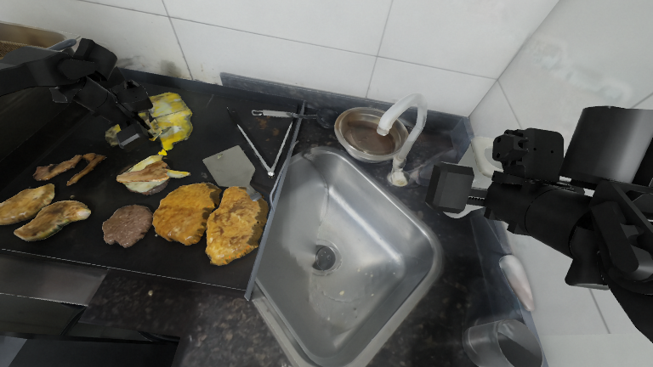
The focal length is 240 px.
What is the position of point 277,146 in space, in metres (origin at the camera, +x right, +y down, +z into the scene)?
(-0.147, -0.111, 0.737)

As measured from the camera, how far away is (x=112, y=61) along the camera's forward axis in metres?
0.549

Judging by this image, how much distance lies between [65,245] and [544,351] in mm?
964

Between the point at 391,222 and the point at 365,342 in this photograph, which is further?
the point at 391,222

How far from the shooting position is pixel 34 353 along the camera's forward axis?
441 millimetres

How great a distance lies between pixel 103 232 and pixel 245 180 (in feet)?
1.043

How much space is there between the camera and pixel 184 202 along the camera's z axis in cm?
57.0

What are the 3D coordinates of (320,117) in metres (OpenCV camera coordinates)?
(-0.019, -0.228, 0.847)

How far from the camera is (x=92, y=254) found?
51.1 cm

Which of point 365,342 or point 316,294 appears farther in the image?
point 316,294

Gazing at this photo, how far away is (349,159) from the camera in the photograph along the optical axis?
0.766 m

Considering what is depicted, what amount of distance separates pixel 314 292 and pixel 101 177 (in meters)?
0.623

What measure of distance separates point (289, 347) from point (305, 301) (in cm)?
20.8

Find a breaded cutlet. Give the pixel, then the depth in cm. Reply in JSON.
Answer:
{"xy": [232, 234], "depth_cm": 53.1}

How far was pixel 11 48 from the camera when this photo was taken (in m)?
0.695

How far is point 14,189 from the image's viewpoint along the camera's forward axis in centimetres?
56.8

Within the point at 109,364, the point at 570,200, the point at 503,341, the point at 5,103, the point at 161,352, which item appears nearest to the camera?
the point at 570,200

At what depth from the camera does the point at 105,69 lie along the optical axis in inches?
21.09
